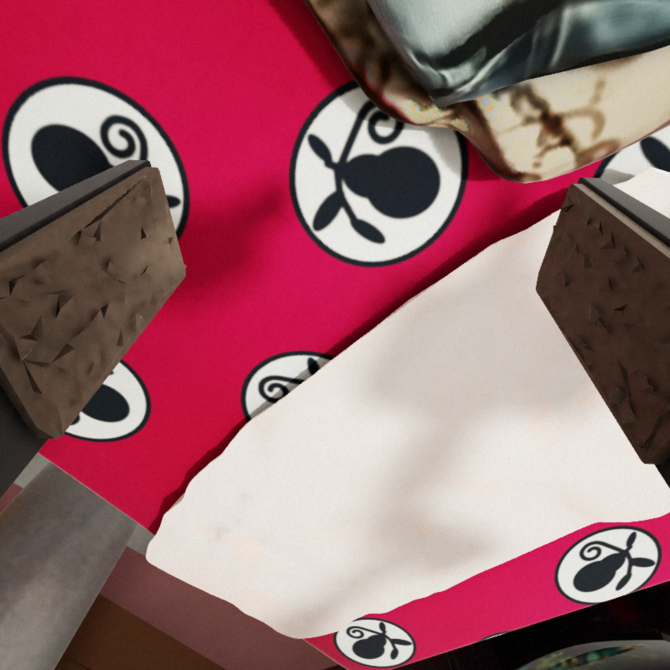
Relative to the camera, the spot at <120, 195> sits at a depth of sixty-six millimetres.
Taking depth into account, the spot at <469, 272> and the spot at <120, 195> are two hundred twenty-seven millimetres apart.
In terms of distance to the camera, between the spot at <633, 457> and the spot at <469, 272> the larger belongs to the spot at <633, 457>.
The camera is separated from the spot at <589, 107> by one hundred sixty-nine millimetres.
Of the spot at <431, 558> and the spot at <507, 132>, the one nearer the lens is the spot at <507, 132>.
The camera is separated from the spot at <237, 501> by three hundred eighty-five millimetres.
